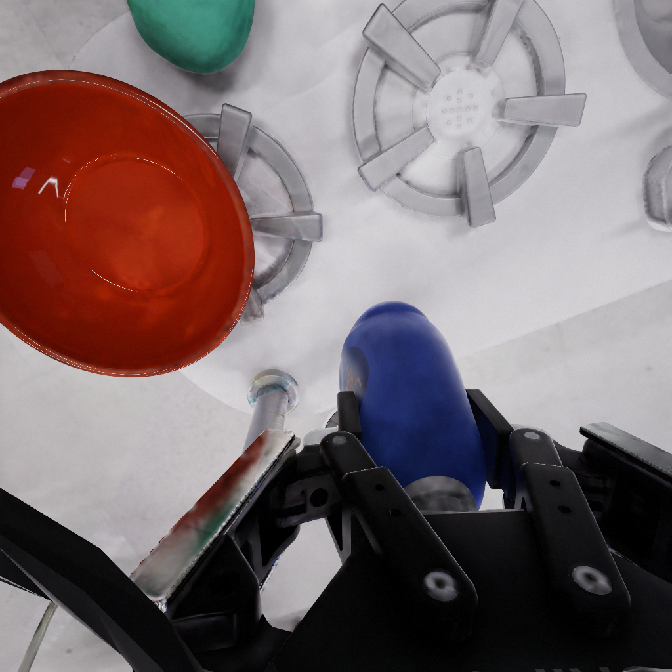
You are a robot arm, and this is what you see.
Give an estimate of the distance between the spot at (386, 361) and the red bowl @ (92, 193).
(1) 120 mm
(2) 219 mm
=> (2) 219 mm
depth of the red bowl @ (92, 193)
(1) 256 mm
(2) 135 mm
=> (1) 256 mm
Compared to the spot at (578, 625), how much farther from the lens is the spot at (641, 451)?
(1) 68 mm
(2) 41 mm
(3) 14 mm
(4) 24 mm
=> (2) 41 mm
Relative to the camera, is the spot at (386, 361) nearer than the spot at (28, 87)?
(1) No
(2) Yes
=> (2) Yes
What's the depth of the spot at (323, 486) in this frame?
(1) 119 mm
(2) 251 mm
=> (1) 119 mm
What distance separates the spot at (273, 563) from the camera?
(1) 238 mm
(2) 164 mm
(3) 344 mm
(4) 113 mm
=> (4) 113 mm
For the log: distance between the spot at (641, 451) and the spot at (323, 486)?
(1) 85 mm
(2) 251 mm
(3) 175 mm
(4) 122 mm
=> (1) 85 mm
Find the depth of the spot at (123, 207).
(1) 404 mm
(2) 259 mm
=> (2) 259 mm
